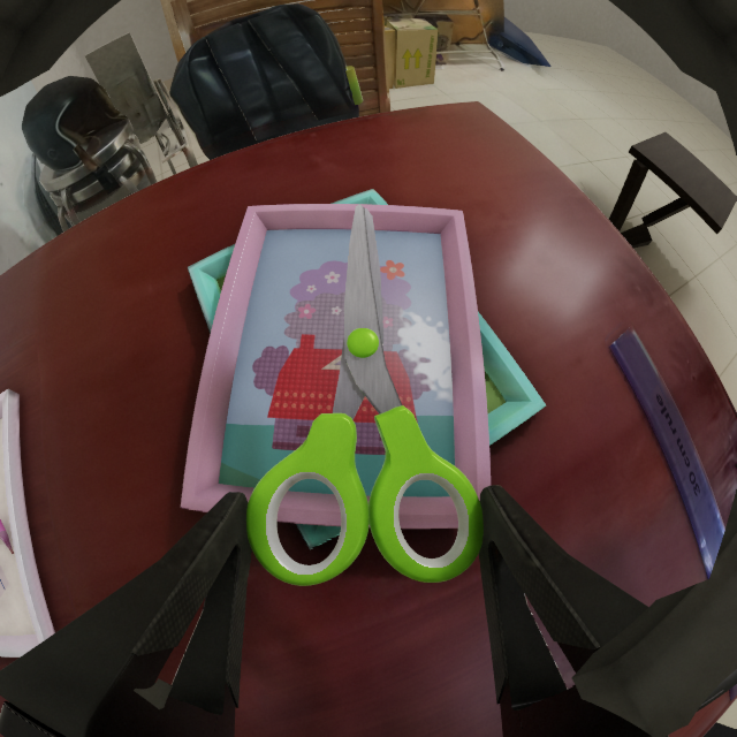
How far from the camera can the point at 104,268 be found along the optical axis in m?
0.234

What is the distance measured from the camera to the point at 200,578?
0.209ft

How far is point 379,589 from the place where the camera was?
157mm

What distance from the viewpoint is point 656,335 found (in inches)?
8.48

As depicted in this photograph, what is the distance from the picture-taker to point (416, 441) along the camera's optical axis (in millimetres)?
102

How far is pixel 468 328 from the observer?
18.2 centimetres

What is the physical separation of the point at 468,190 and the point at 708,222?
1.158 m

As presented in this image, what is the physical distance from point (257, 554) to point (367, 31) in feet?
3.181

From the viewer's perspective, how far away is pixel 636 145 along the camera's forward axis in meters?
0.862

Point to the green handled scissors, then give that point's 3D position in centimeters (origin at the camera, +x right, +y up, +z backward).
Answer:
(407, 450), at (1.1, -2.3, -10.1)

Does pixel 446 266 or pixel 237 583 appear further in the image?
pixel 446 266

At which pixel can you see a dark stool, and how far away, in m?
[679, 171], 0.836 m

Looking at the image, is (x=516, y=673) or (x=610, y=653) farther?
(x=516, y=673)

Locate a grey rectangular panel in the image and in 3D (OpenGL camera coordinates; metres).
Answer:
(121,75), at (-0.802, 0.951, -0.757)

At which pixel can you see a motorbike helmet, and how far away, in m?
[53,124], 0.496 m

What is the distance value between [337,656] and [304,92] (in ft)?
2.471

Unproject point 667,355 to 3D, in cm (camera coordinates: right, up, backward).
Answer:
(21.5, 1.0, -20.9)

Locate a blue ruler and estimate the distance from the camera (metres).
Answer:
[666,427], 0.185 metres

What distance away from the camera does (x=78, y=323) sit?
215mm

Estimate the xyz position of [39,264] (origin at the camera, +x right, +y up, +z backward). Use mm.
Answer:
(-303, 96, -241)

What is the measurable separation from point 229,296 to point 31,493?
19.1 centimetres

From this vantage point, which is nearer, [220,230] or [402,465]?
[402,465]
